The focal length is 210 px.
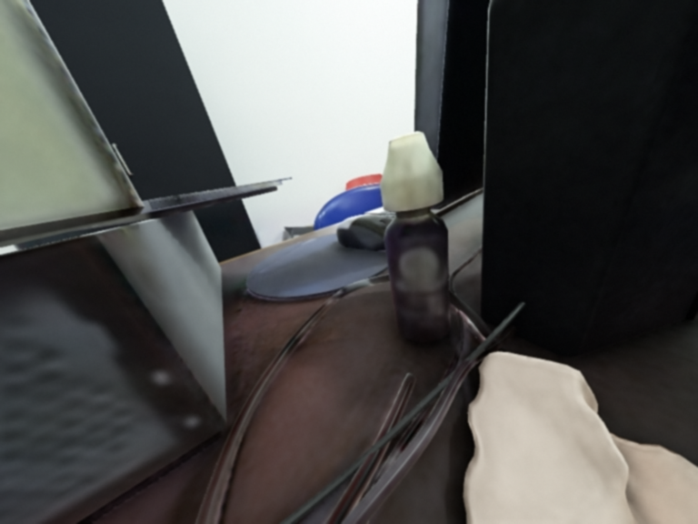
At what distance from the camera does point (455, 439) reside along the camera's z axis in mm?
84

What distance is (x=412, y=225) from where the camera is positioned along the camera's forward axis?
0.350ft

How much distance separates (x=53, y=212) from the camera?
6.9 cm

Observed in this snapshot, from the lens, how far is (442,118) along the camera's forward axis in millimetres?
180

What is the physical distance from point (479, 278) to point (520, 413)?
0.127 meters

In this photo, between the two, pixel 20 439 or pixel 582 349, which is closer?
pixel 20 439

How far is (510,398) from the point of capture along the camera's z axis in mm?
77

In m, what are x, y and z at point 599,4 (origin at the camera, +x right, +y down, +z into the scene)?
(0.079, -0.081, 0.067)

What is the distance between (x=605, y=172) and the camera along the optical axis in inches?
2.97

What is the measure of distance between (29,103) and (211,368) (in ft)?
0.396

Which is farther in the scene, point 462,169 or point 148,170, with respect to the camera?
point 148,170

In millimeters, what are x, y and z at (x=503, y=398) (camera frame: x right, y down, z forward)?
(57, 51, 78)

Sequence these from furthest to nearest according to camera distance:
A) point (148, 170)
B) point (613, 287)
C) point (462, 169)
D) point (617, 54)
point (148, 170) > point (462, 169) > point (613, 287) > point (617, 54)

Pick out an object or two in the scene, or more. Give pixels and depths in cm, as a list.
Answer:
- dark purple bottle [430,319]: 12.1 cm

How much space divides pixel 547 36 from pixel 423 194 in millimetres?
67

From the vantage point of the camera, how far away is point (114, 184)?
83 mm

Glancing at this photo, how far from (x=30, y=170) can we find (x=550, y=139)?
0.596ft

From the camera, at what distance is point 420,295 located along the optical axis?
0.116m
